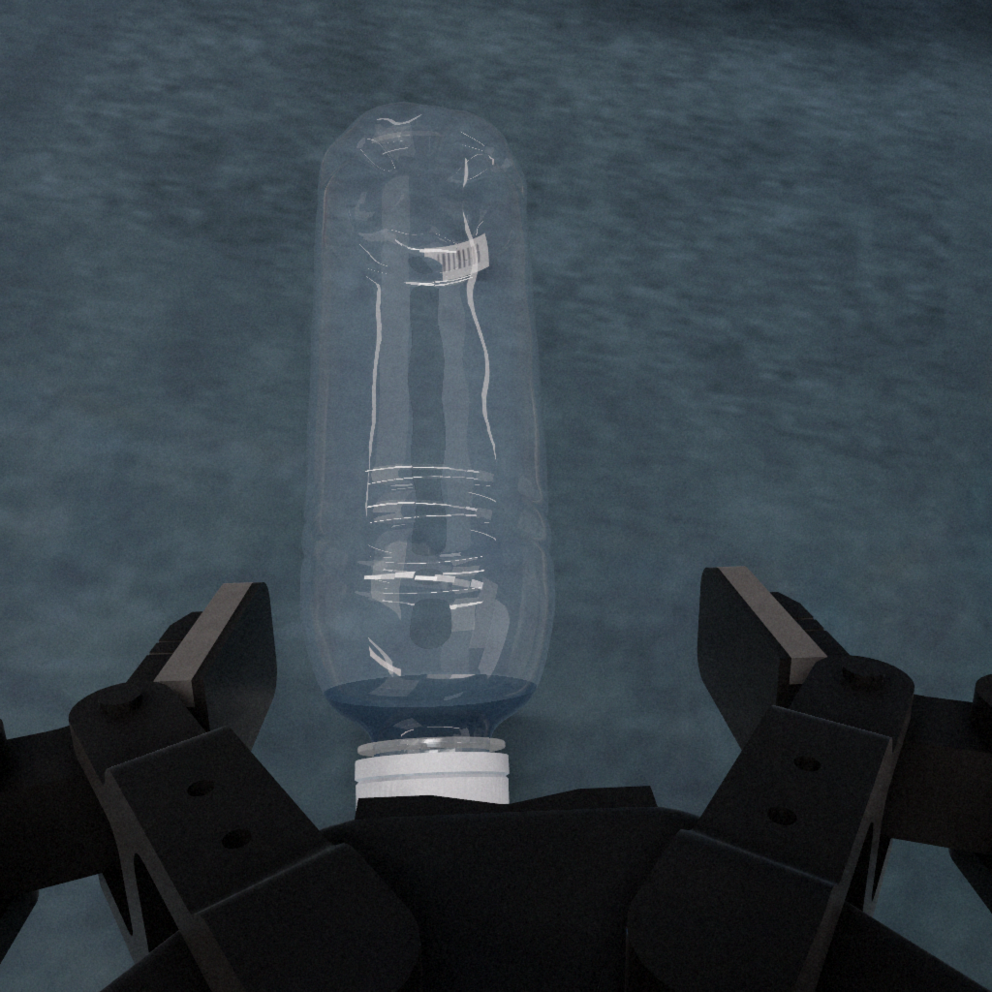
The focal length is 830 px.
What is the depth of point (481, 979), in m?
0.064
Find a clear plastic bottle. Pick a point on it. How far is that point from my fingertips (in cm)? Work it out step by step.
Where the fingertips would meet: pixel (487, 616), depth ≈ 15.3 cm
Clear plastic bottle: pixel (427, 654), depth ≈ 15.3 cm
Forward = object depth - fingertip depth = 15.3 - 15.3 = 0.0 cm
Right of the fingertips ≈ -1.1 cm
Down from the fingertips ≈ 0.7 cm
Straight-line distance = √(forward² + right² + down²) = √(0.0² + (-1.1)² + 0.7²) = 1.3 cm
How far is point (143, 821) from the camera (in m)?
0.074
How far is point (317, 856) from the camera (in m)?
0.066
